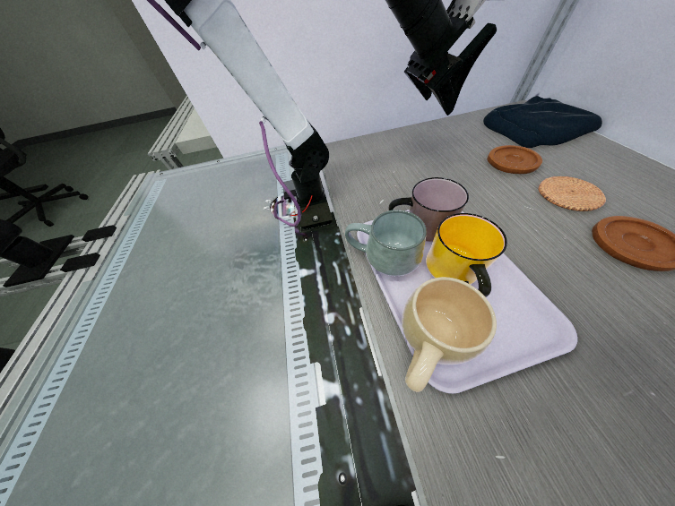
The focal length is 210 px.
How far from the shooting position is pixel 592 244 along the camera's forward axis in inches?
14.04

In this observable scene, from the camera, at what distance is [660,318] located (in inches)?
11.11

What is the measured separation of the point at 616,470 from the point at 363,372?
0.263 m

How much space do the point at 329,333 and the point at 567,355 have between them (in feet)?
1.033

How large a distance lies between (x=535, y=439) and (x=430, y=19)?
571 mm

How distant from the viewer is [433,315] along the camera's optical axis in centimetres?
30.7

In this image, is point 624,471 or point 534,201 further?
point 534,201

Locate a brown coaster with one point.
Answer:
[501, 159]

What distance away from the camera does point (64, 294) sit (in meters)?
0.420

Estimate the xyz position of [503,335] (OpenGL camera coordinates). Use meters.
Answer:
(0.231, -0.116, -0.288)

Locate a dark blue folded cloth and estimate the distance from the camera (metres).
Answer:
(548, 113), 0.565 metres

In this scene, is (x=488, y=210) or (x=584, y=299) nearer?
(x=584, y=299)

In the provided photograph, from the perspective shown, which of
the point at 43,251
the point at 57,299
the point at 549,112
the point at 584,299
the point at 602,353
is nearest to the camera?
the point at 602,353

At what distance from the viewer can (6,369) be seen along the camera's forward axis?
0.340 meters

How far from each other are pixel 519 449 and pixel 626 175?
1.969 ft

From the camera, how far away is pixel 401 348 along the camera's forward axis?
29.4 centimetres

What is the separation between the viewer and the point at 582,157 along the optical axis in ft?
1.612

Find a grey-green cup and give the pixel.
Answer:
[386,249]

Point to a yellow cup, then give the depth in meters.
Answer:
(462, 233), 0.342 meters

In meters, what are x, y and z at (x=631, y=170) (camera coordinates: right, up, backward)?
(0.634, 0.176, -0.449)

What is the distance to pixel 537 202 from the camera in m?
0.424

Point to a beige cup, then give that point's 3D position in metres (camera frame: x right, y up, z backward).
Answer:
[455, 321], at (0.170, -0.100, -0.296)
